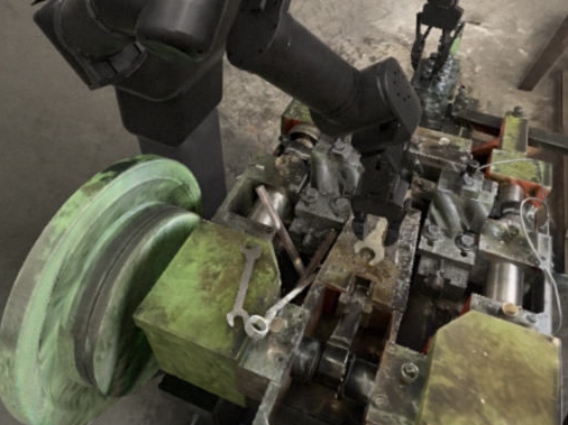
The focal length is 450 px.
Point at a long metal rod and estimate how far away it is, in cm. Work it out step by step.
Location: (290, 250)
Endpoints: (259, 186), (302, 273)
Size in the image = √((302 − 259)² + (273 − 186)²) = 97 px
Actual size ≈ 19.9 cm
Distance from the camera = focal length × actual size / size in the image = 450 × 19.9 / 97 = 92.3 cm
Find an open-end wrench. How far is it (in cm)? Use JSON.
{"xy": [250, 255], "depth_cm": 82.0}
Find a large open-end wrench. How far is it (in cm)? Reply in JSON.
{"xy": [372, 246], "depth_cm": 88.0}
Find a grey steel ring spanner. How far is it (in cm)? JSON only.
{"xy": [257, 334], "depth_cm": 70.1}
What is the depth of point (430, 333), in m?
0.887
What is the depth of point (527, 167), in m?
1.079
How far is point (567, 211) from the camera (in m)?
2.034
